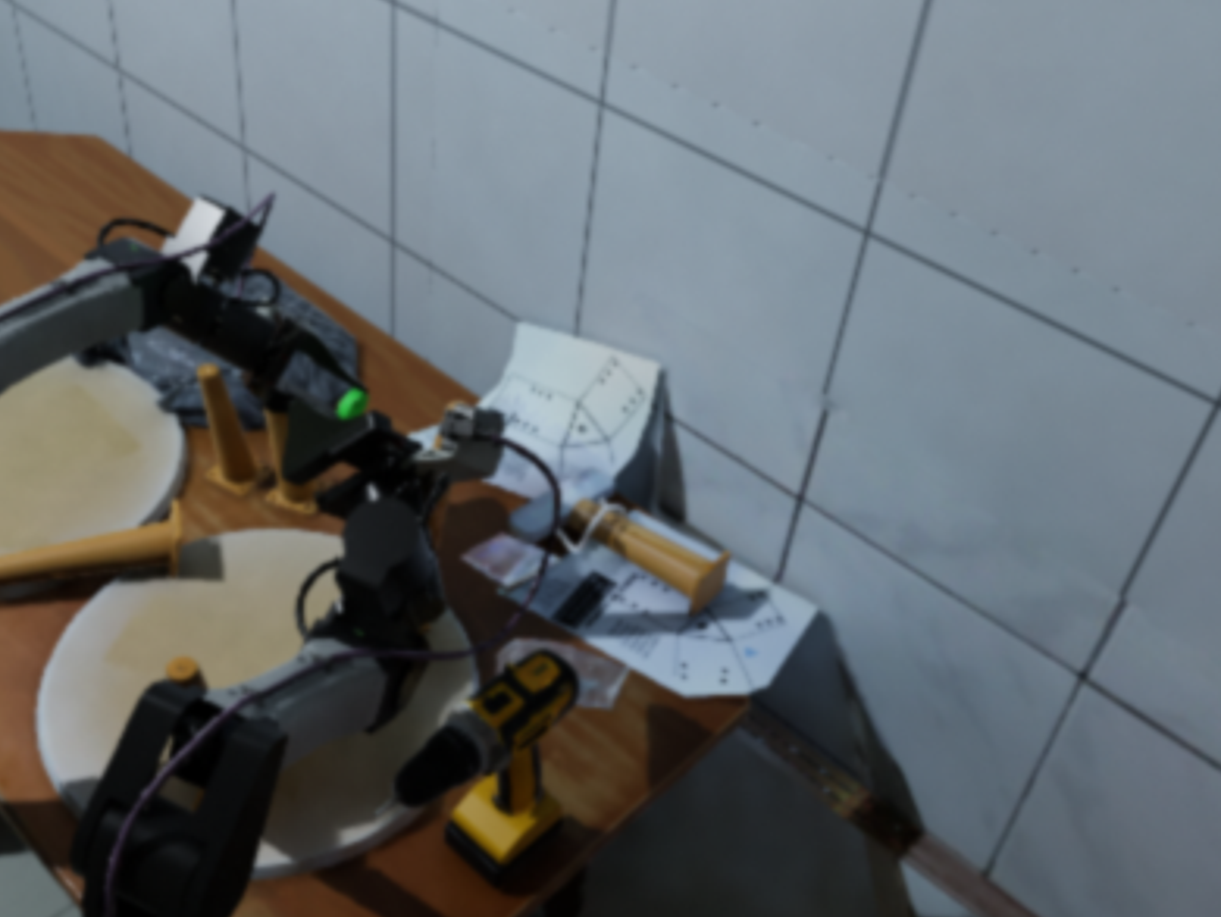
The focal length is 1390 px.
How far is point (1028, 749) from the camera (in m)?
1.381
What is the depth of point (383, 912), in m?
1.221
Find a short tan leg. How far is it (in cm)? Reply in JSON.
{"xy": [640, 552], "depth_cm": 151.6}
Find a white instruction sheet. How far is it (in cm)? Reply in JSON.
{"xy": [684, 646], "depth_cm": 146.0}
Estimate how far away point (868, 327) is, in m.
1.299
